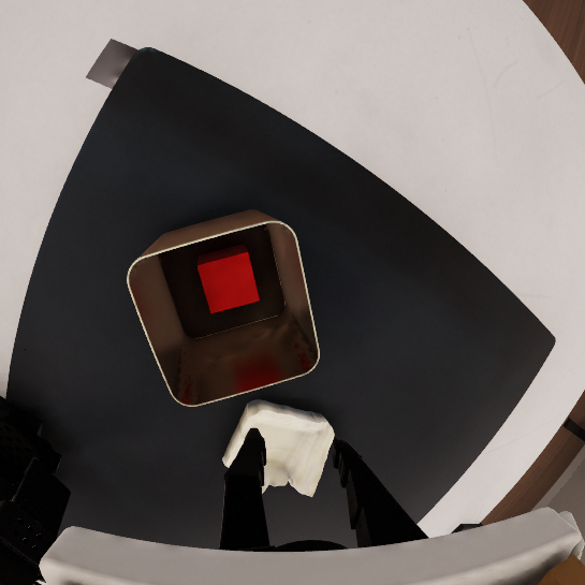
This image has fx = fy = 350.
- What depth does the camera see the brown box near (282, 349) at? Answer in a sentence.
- The estimated depth of the brown box near (282, 349) from the camera is 19.2 cm.
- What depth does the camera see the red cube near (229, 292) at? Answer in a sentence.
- The estimated depth of the red cube near (229, 292) from the camera is 19.5 cm.
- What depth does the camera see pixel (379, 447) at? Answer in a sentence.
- The estimated depth of pixel (379, 447) from the camera is 30.1 cm.
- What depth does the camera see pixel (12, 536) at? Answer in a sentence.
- The estimated depth of pixel (12, 536) from the camera is 11.6 cm.
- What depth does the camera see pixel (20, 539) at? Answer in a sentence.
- The estimated depth of pixel (20, 539) from the camera is 12.0 cm.
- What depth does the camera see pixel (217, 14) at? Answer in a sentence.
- The estimated depth of pixel (217, 14) from the camera is 17.3 cm.
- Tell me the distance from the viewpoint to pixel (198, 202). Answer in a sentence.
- From the viewpoint of this photo, pixel (198, 202) is 20.6 cm away.
